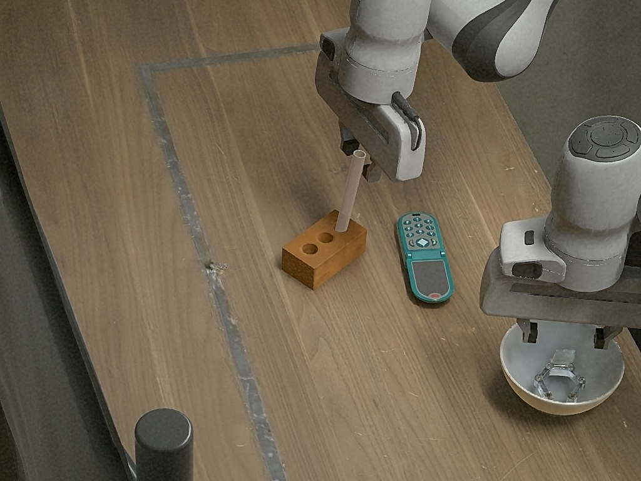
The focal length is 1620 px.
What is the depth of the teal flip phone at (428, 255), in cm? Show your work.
Physical span ≈ 5.4 cm
Edges: (403, 262), (445, 252)
Apparent span = √((445 - 403)² + (262 - 252)²) = 43 px
Distance from the camera = focal length × physical span / apparent span = 1620 × 5.4 / 43 = 203.4 cm
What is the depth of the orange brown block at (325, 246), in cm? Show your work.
Physical span ≈ 10.8 cm
Edges: (289, 275), (357, 223)
Apparent span = √((357 - 289)² + (275 - 223)²) = 86 px
Distance from the camera = focal length × physical span / apparent span = 1620 × 10.8 / 86 = 203.4 cm
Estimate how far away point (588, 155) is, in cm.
158.2
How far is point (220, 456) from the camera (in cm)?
178.6
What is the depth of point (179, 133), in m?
2.192
